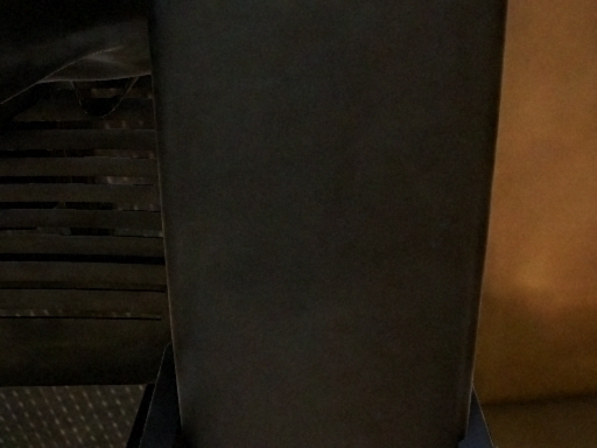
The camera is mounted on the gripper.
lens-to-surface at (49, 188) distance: 366 millimeters
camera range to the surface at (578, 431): 488 millimeters
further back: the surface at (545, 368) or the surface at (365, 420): The surface at (545, 368)
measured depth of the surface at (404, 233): 88 millimeters
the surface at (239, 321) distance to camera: 93 millimeters
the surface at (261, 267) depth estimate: 90 millimeters
